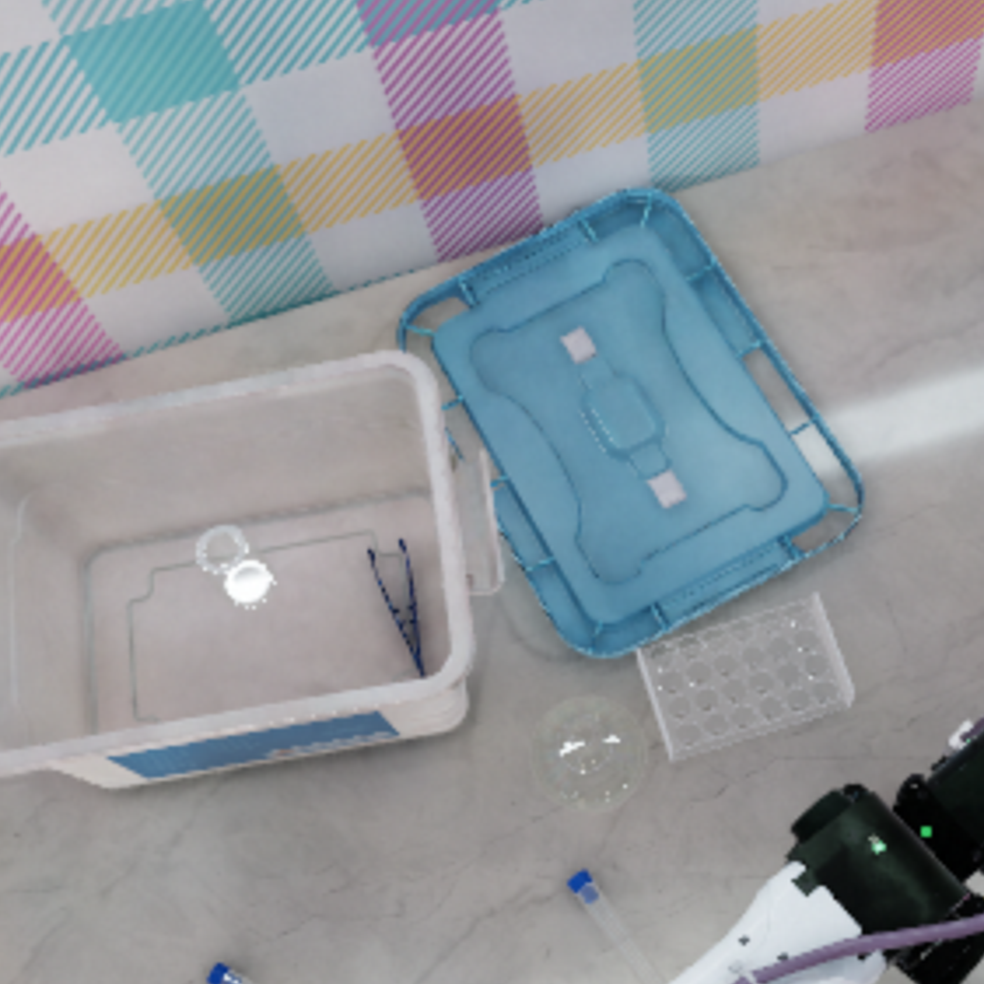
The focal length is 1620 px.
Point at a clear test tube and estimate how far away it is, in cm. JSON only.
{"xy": [600, 915], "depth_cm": 107.0}
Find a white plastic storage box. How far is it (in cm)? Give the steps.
Location: (50, 635)
Edges: (175, 392), (239, 766)
Span in the image = √((239 - 175)² + (766 - 392)²) = 379 px
Physical span ≈ 25.7 cm
Distance from the camera = focal length · physical span / span in the image = 1620 · 25.7 / 379 = 109.9 cm
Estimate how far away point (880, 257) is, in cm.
123.5
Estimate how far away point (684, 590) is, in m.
1.15
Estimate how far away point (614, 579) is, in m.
1.16
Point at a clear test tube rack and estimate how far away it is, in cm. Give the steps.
Location: (723, 695)
Edges: (653, 707), (838, 647)
Span in the image = √((838 - 653)² + (707 - 647)²) = 194 px
Physical span ≈ 13.2 cm
Distance from the camera = focal length · physical span / span in the image = 1620 · 13.2 / 194 = 110.2 cm
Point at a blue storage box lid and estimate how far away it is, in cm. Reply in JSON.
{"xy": [614, 460], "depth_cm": 119.8}
